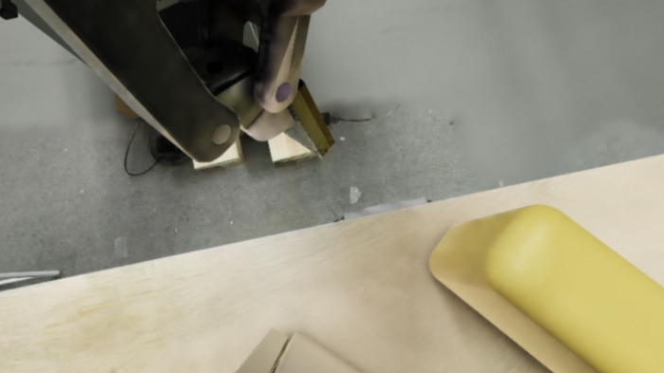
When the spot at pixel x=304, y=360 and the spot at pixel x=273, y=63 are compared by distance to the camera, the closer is the spot at pixel x=273, y=63.
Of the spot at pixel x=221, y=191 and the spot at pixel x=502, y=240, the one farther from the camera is the spot at pixel x=221, y=191.
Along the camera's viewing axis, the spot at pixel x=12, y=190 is 1276 millimeters out.
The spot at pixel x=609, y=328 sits 201 millimeters from the camera.
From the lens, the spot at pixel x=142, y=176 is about 1284 millimeters away.
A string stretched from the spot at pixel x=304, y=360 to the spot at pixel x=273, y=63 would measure 248 millimeters.
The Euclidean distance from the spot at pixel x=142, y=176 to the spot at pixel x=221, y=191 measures 273 millimeters.
